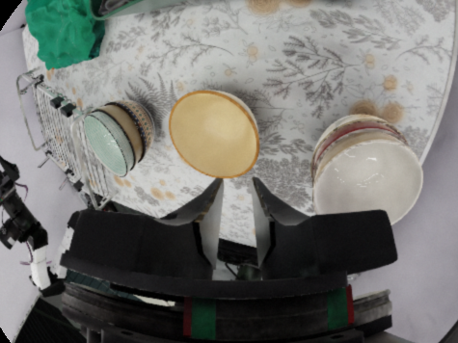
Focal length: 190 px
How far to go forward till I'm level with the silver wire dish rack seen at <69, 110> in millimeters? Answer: 166 mm
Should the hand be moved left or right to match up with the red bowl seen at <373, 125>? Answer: right
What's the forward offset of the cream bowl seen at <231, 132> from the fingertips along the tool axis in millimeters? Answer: 119 mm
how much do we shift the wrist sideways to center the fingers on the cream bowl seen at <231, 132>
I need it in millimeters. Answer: left: 8 mm
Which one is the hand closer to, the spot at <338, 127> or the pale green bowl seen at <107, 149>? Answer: the spot at <338, 127>
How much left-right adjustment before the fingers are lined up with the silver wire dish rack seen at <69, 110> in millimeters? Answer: left: 315 mm
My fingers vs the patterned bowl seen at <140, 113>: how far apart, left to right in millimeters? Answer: left: 144 mm
